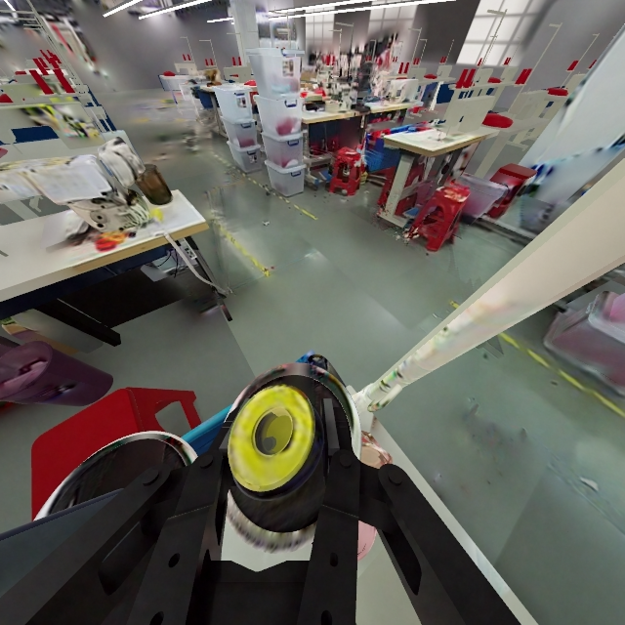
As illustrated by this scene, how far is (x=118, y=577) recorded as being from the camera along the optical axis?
0.061 metres

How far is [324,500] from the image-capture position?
0.065 m

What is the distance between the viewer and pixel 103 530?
57 millimetres

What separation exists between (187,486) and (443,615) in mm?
84

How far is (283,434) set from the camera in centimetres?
9.5

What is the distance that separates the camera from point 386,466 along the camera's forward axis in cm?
7.6

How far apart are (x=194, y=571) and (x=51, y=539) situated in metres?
0.117

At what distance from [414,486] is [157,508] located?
0.095 meters

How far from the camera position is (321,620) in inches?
1.62

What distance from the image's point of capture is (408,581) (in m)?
0.060

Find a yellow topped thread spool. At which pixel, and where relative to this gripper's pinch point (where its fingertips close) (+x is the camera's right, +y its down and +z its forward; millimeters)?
(257, 479), offset (-4, -7, -52)

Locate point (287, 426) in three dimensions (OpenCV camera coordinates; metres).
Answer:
(-0.013, 0.059, 0.097)

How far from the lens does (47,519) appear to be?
3.88 inches

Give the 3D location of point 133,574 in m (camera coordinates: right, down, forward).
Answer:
(-0.060, 0.088, 0.062)

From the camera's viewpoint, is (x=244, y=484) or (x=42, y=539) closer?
(x=244, y=484)

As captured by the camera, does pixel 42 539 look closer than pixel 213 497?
No

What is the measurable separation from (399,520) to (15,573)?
6.20 inches
